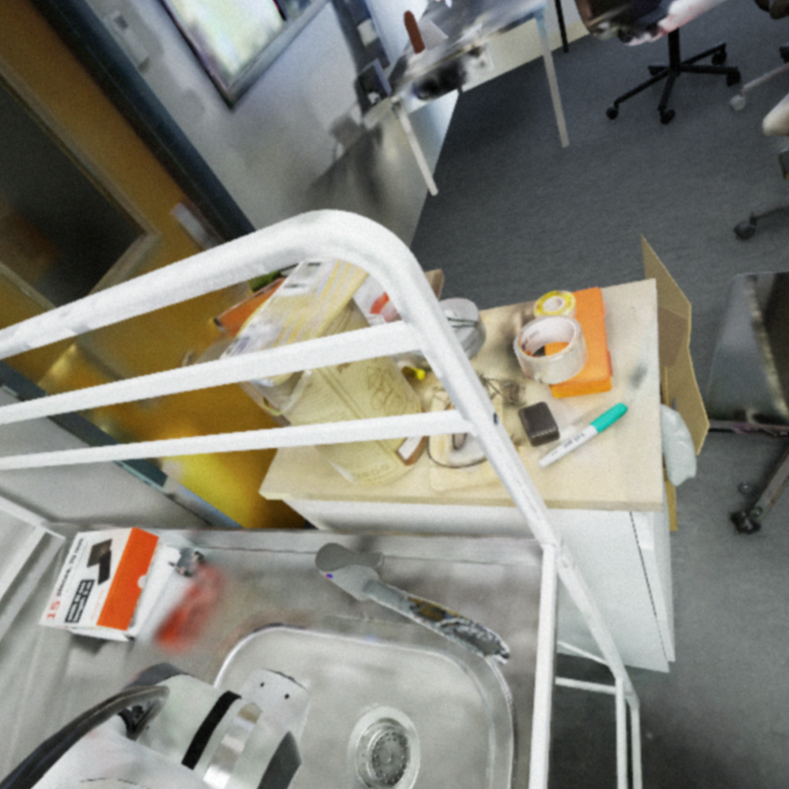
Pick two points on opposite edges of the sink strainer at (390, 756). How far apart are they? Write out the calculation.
Physical size: about 7.6 cm
Opposite edges: (357, 756), (409, 756)
Apparent size = 409 - 357 = 52 px
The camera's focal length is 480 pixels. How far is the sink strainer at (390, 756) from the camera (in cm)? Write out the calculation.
Distance = focal length * physical size / apparent size = 480 * 7.6 / 52 = 70.2 cm
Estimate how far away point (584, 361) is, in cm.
68.4
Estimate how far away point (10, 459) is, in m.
0.759
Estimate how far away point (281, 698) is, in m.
0.493
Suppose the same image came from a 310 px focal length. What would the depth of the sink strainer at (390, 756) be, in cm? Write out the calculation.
Distance = focal length * physical size / apparent size = 310 * 7.6 / 52 = 45.3 cm
